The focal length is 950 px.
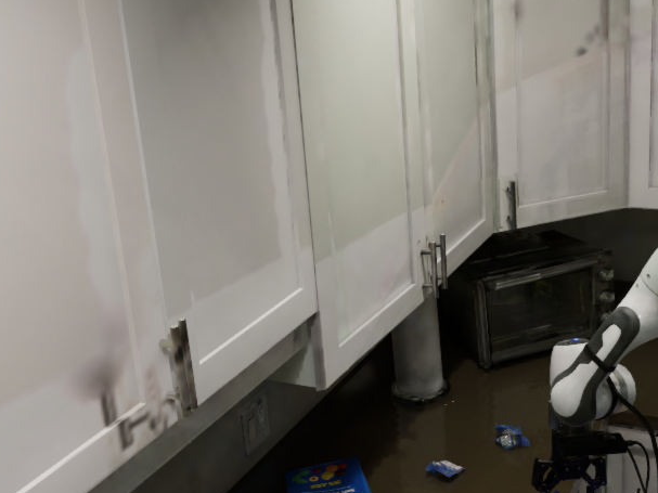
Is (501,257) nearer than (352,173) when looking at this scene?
No

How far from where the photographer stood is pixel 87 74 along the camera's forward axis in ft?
3.68

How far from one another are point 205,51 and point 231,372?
472 mm

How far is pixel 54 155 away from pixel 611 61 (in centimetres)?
173.4

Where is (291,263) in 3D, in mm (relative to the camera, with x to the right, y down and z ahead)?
(-62, 28, 1576)

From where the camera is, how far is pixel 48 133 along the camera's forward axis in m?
1.08

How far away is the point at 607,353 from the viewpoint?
1.67 metres

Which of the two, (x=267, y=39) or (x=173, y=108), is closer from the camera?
(x=173, y=108)

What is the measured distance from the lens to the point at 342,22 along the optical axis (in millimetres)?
1652

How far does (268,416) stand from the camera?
2161 millimetres

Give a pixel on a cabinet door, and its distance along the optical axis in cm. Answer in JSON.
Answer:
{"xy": [453, 99], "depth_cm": 214.8}

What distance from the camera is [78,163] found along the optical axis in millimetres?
1123

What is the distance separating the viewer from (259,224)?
148.0 centimetres

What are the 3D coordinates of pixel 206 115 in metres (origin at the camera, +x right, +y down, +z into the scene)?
(-0.171, -0.184, 1.333)

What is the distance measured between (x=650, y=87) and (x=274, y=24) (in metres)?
1.34

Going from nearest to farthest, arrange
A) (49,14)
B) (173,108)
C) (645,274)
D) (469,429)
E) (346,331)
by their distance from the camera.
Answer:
(49,14), (173,108), (645,274), (346,331), (469,429)

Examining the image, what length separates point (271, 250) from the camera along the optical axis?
1.52 metres

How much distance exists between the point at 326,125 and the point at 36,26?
673mm
